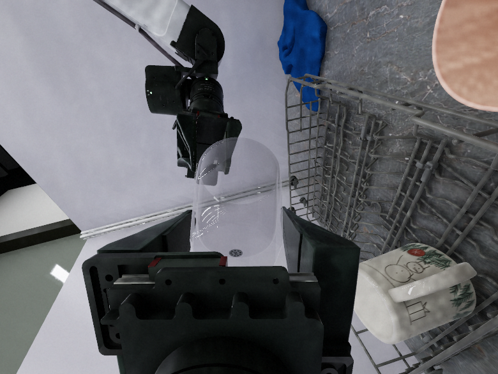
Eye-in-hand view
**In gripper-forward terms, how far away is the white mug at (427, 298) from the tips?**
Looks like 2.0 in.

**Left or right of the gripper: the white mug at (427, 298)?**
Pretty sure it's right.

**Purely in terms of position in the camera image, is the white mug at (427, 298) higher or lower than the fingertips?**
The white mug at (427, 298) is lower in the camera image.

